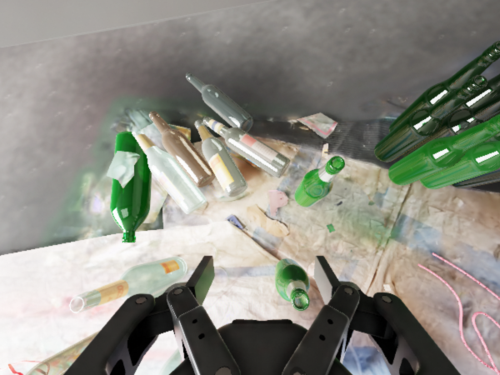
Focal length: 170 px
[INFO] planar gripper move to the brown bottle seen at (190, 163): 8.4 inches left and 2.8 inches up
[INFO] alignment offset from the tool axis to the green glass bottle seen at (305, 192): 3.6 inches right and 0.5 inches up
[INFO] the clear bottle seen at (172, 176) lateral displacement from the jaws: 9.8 inches left
